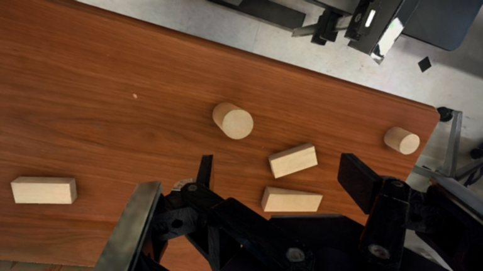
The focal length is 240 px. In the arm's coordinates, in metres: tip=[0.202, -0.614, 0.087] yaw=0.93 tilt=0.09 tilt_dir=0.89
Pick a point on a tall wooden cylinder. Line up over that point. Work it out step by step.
Tall wooden cylinder: pixel (234, 116)
Going straight down, the gripper lands at: (245, 111)
Gap right in the image ~ -0.021 m
Gap up in the image ~ 0.011 m, after correcting for the viewing angle (in raw pixels, the point is below the landing spot)
Image right, in the arm's axes = (cos(yaw), sin(yaw)) = (cos(0.93), sin(0.93)) = (0.598, 0.802)
Image up, in the arm's axes = (-sin(yaw), cos(yaw)) = (-0.802, 0.598)
Move = gap right * image right + gap up * image up = -0.021 * (0.598, 0.802) + 0.011 * (-0.802, 0.598) = (-0.021, -0.010) m
Goal = tip + move = (0.202, -0.614) + (-0.021, -0.010) = (0.181, -0.624) m
Length of the move = sqrt((-0.021)**2 + (-0.010)**2) = 0.023 m
Lined up before moving (within 0.02 m)? 0.023 >= 0.02, so no
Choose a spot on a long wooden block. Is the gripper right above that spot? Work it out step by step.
Long wooden block: pixel (295, 202)
Going straight down, the gripper lands at: (245, 111)
Gap right in the image ~ 0.073 m
Gap up in the image ~ -0.134 m
Image right, in the arm's axes = (cos(yaw), sin(yaw)) = (cos(0.93), sin(0.93)) = (0.598, 0.802)
Image up, in the arm's axes = (-sin(yaw), cos(yaw)) = (-0.802, 0.598)
Move = gap right * image right + gap up * image up = 0.073 * (0.598, 0.802) + (-0.134) * (-0.802, 0.598) = (0.151, -0.022) m
Goal = tip + move = (0.202, -0.614) + (0.151, -0.022) = (0.353, -0.636) m
Length of the move = sqrt(0.151**2 + (-0.022)**2) = 0.153 m
Lined up (within 0.02 m)? 0.153 >= 0.02, so no
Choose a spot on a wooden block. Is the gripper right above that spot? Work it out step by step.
Wooden block: pixel (285, 164)
Going straight down, the gripper lands at: (245, 111)
Gap right in the image ~ 0.053 m
Gap up in the image ~ -0.069 m
Image right, in the arm's axes = (cos(yaw), sin(yaw)) = (cos(0.93), sin(0.93)) = (0.598, 0.802)
Image up, in the arm's axes = (-sin(yaw), cos(yaw)) = (-0.802, 0.598)
Move = gap right * image right + gap up * image up = 0.053 * (0.598, 0.802) + (-0.069) * (-0.802, 0.598) = (0.087, 0.001) m
Goal = tip + move = (0.202, -0.614) + (0.087, 0.001) = (0.289, -0.613) m
Length of the move = sqrt(0.087**2 + 0.001**2) = 0.087 m
Lined up (within 0.02 m)? 0.087 >= 0.02, so no
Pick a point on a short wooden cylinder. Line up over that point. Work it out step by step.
Short wooden cylinder: pixel (392, 137)
Going straight down, the gripper lands at: (245, 111)
Gap right in the image ~ 0.200 m
Gap up in the image ~ -0.038 m
Image right, in the arm's axes = (cos(yaw), sin(yaw)) = (cos(0.93), sin(0.93)) = (0.598, 0.802)
Image up, in the arm's axes = (-sin(yaw), cos(yaw)) = (-0.802, 0.598)
Move = gap right * image right + gap up * image up = 0.200 * (0.598, 0.802) + (-0.038) * (-0.802, 0.598) = (0.150, 0.138) m
Goal = tip + move = (0.202, -0.614) + (0.150, 0.138) = (0.352, -0.476) m
Length of the move = sqrt(0.150**2 + 0.138**2) = 0.204 m
Lined up before moving (within 0.02 m)? 0.204 >= 0.02, so no
